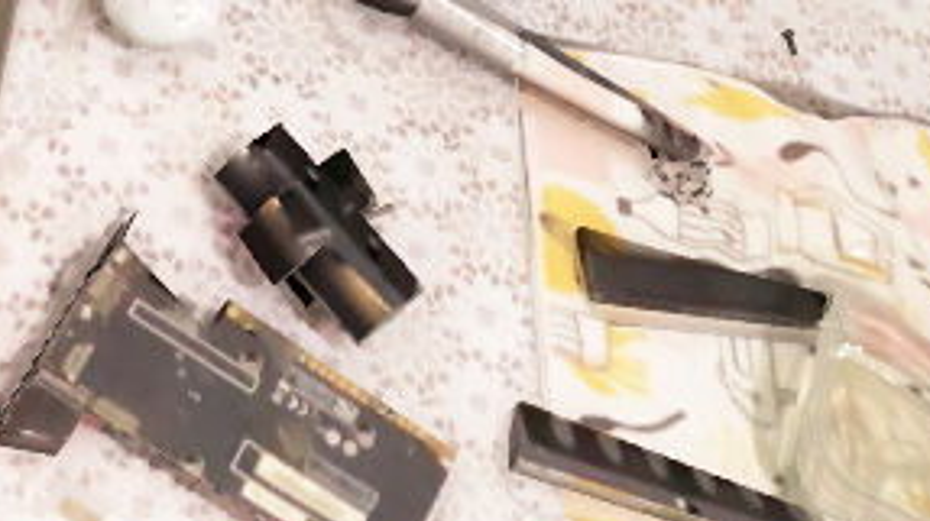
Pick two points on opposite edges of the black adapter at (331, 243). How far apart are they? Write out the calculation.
Real size ≈ 8.5 cm
Edges: (246, 144), (395, 316)
Size in pixels = √((395 − 246)² + (316 − 144)²) = 228 px
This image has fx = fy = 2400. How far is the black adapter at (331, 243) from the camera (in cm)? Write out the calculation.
Distance = focal length × real size ÷ size in pixels = 2400 × 8.5 ÷ 228 = 89.5 cm
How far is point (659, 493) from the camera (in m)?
0.926
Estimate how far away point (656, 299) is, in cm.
97.0
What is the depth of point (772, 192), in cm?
102.5
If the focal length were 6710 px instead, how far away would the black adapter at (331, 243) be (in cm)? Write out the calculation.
Distance = focal length × real size ÷ size in pixels = 6710 × 8.5 ÷ 228 = 250.2 cm
